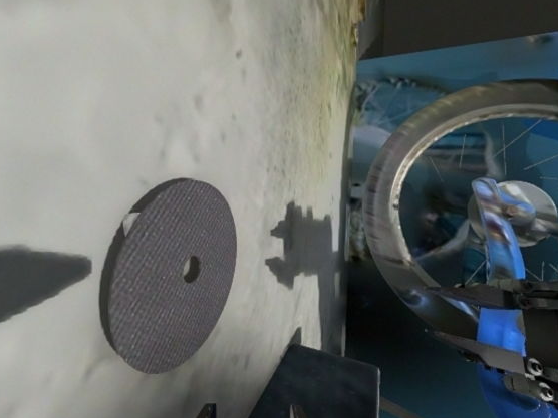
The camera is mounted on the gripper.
Q: Is point (502, 351) left or right of the robot hand?
A: right
Q: If the jaws kept going straight ahead, would they pass within 1 in of point (201, 247)?
A: no
Q: Give the along-axis distance from the fingertip plane to the grey grinding disc at (150, 343).
A: 2.9 in
Q: lateral delta fingertips to the grey grinding disc at (150, 343)
A: left: 2.1 in
Q: Report the distance point (502, 351) lies ahead of the fingertips along the gripper's heading.
A: 4.6 in
Q: If the gripper moves 1.9 in in the direction it points, is it still short of point (201, 247), or not?
A: yes
